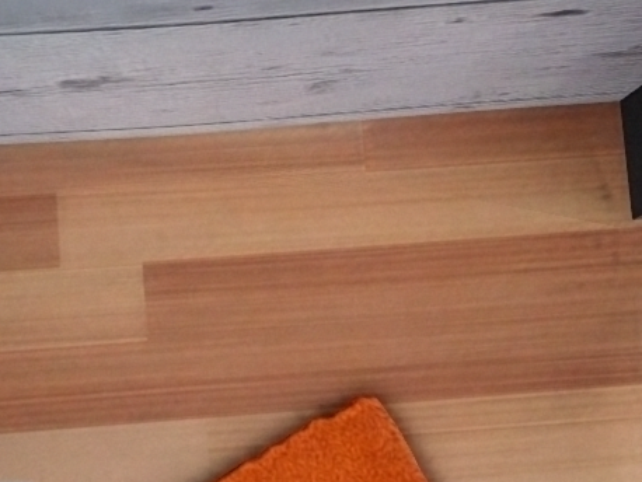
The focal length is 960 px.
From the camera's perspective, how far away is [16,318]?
1.172 feet

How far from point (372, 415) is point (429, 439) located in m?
0.03

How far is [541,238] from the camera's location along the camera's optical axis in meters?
0.37

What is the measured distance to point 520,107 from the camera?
37.8 centimetres

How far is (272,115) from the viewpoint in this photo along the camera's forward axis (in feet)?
1.16

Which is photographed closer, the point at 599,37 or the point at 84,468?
the point at 599,37

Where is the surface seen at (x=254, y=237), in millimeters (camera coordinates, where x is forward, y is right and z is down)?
(366, -25, -1)

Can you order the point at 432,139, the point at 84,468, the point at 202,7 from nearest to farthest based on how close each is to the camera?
the point at 202,7 → the point at 84,468 → the point at 432,139

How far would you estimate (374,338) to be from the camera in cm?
36.4

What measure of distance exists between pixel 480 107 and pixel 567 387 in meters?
0.11

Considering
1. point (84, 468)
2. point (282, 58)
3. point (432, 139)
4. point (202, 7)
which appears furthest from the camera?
point (432, 139)

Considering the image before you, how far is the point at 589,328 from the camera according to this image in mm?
370

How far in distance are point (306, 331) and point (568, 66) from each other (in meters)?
0.13

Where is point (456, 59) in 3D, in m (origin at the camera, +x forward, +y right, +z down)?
(0.306, 0.043, -0.057)

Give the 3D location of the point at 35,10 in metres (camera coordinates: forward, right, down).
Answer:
(0.232, -0.069, -0.055)

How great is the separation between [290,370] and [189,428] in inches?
1.71

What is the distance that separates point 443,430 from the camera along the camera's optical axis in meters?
0.36

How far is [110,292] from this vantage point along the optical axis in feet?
1.18

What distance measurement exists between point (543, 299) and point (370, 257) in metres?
0.07

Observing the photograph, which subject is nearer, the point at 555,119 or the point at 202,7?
the point at 202,7

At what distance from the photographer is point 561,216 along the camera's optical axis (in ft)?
1.23

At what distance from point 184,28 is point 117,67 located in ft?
0.12
